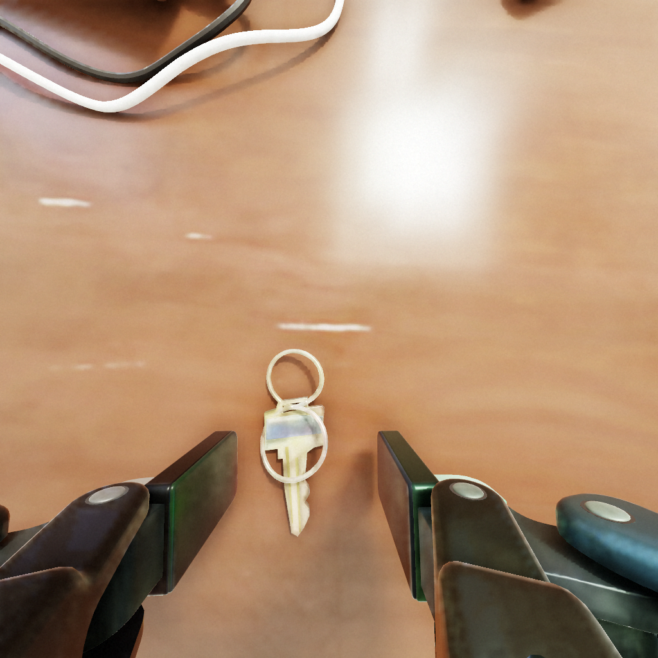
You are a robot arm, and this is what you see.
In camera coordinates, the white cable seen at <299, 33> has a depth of 10.5 centimetres.
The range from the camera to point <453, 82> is 11.3 centimetres.
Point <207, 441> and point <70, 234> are 10.5 centimetres apart.
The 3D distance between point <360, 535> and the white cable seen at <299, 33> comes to 20.3 centimetres.
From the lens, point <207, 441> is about 7.6 centimetres away.
